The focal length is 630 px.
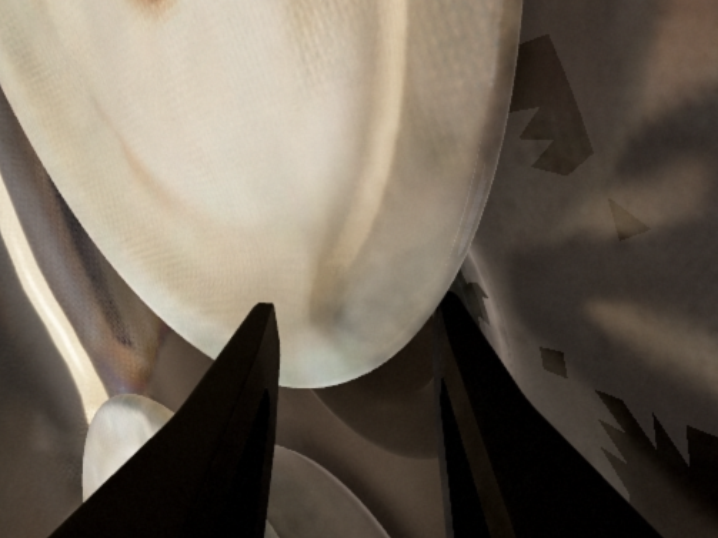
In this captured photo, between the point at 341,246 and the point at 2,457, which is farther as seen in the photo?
the point at 2,457

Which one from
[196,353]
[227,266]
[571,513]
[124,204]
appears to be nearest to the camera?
[571,513]

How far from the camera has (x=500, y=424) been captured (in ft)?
0.250

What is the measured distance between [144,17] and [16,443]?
19.8 centimetres

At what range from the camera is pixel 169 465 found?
0.244 ft

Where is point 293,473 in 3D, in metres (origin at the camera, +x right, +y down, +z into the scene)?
(-0.018, 0.056, 0.175)

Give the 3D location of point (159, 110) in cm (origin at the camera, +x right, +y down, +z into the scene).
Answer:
(-4.9, -3.9, 15.4)

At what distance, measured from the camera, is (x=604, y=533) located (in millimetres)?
61

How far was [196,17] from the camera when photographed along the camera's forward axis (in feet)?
0.413

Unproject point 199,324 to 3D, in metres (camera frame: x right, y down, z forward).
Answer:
(-0.042, 0.015, 0.167)

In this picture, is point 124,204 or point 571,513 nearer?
point 571,513

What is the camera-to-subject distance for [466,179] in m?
0.078

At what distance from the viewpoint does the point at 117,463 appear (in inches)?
7.83

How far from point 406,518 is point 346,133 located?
0.109 metres

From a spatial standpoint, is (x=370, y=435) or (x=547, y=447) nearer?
(x=547, y=447)

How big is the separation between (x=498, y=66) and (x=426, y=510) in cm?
12.3

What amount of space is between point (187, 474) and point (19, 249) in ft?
0.707

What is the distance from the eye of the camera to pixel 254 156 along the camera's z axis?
0.433ft

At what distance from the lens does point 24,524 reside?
264 millimetres

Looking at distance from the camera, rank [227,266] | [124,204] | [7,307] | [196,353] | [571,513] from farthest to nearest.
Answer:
1. [7,307]
2. [196,353]
3. [124,204]
4. [227,266]
5. [571,513]

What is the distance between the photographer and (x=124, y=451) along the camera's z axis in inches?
7.37
